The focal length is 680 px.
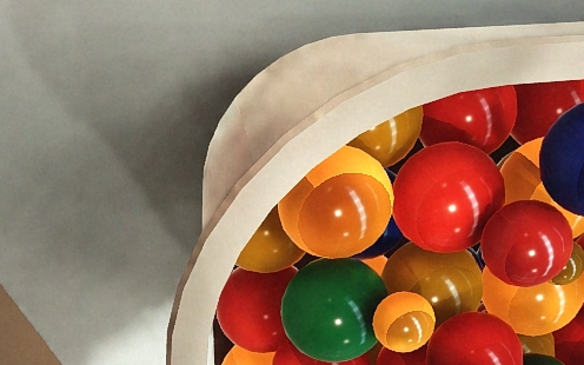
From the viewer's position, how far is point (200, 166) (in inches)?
6.19

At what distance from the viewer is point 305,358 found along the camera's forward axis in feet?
0.397

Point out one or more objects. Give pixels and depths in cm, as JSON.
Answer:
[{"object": "orange bead", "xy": [405, 316], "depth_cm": 10.3}, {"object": "red bead", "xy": [515, 251], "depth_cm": 9.9}]

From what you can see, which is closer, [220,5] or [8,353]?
[220,5]

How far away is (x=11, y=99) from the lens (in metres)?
0.139

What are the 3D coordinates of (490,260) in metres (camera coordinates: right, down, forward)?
(0.030, 0.012, 0.102)

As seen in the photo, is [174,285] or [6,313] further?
[6,313]

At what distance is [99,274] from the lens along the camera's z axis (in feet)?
0.536

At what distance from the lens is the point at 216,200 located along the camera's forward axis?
0.099 metres

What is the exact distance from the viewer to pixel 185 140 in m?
0.153

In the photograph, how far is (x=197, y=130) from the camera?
15.3 centimetres

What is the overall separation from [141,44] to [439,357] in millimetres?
85

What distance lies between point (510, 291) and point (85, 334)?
106 mm

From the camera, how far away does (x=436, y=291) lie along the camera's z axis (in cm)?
11.4

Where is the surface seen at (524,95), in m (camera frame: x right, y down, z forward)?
(0.041, -0.015, 0.121)

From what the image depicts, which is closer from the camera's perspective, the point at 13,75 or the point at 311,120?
the point at 311,120
